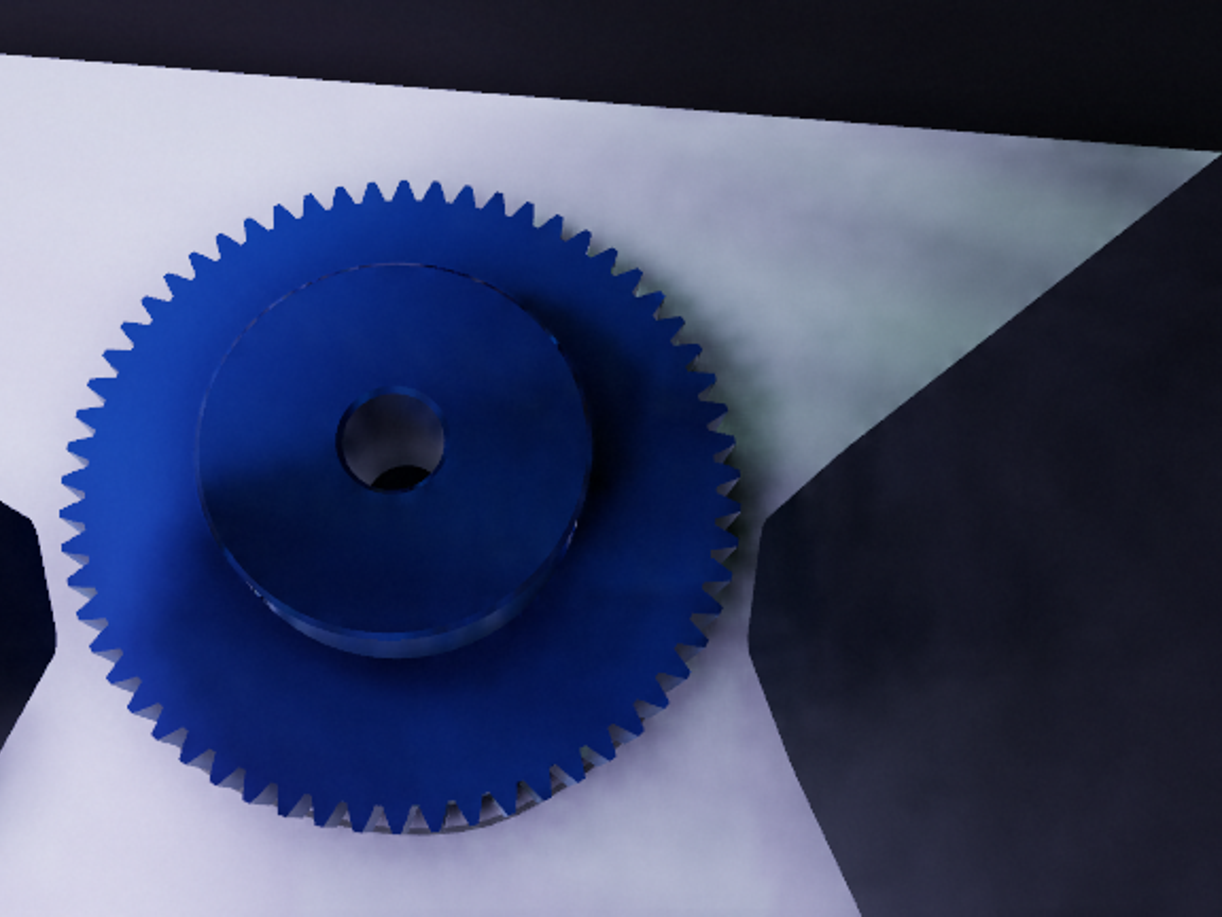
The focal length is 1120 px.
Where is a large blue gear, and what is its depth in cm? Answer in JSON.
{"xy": [270, 542], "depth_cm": 9.1}
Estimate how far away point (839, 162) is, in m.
0.125
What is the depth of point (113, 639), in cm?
9.9
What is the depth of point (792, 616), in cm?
7.6
